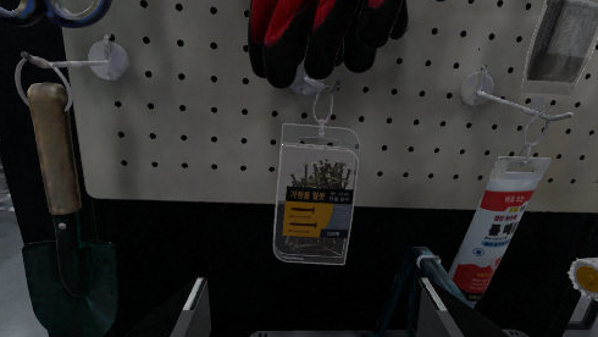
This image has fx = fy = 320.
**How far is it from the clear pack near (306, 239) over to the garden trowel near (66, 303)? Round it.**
20 cm

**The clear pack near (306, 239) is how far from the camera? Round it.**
26 cm

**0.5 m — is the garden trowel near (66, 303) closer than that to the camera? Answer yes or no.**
Yes

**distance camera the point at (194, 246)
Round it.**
42 cm

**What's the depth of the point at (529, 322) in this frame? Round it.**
51 cm

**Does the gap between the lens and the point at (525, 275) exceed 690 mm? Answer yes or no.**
No

